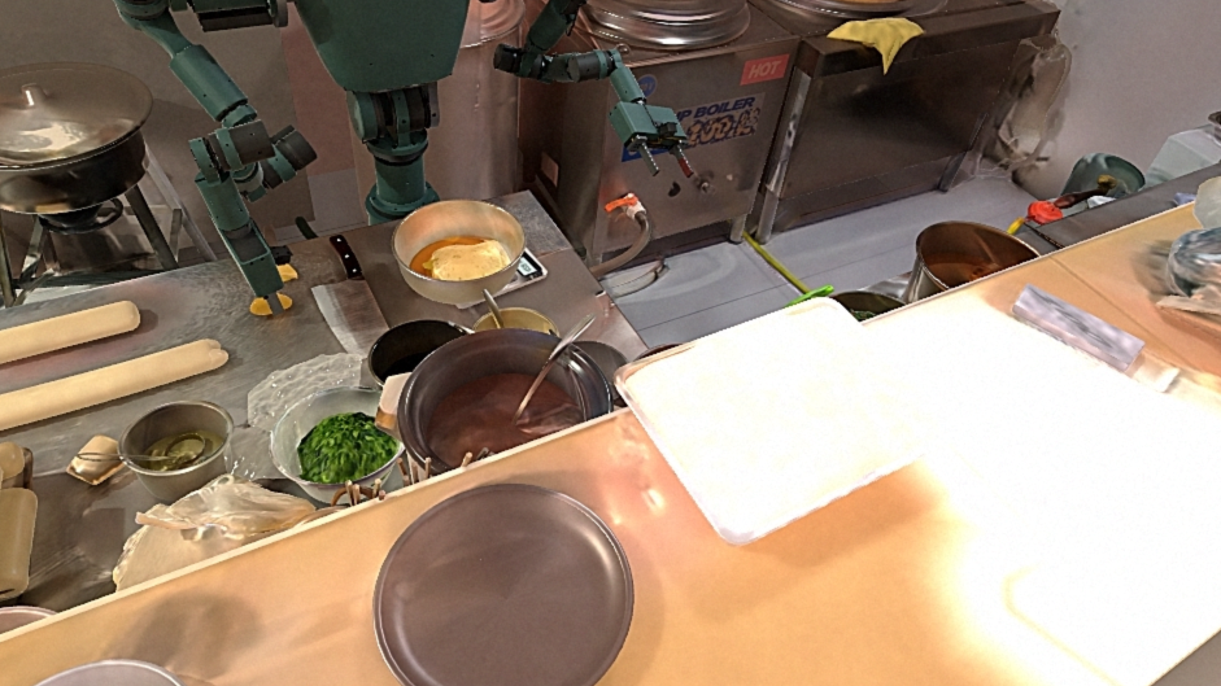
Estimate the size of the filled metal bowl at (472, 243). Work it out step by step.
Actual span ≈ 22.0 cm
Opposite edges: (393, 251), (524, 251)
Span in the image = 524 - 393 = 131 px
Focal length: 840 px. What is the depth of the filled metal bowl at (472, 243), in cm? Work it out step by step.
Depth = focal length * actual span / span in the image = 840 * 22.0 / 131 = 141.1 cm
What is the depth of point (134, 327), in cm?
130.9
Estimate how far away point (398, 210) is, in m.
1.79
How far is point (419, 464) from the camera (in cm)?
97.4
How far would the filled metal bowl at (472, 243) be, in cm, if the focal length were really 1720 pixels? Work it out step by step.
Depth = focal length * actual span / span in the image = 1720 * 22.0 / 131 = 288.9 cm
